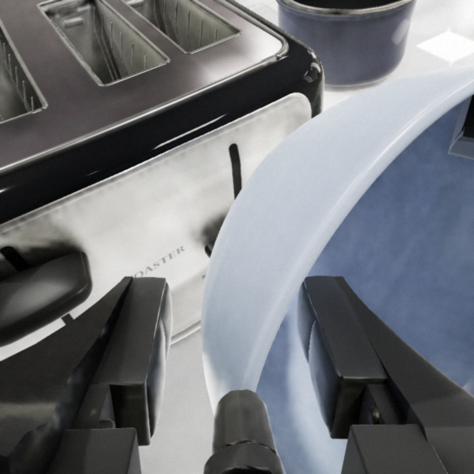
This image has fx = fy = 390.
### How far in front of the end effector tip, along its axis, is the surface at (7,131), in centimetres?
7.7

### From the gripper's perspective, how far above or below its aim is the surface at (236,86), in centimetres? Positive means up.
+5.8

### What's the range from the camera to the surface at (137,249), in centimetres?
20.5

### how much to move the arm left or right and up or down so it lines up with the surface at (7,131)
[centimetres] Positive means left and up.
(+9.6, +4.1)

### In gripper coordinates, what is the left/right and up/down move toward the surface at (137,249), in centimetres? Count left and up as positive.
(+4.7, -2.1)

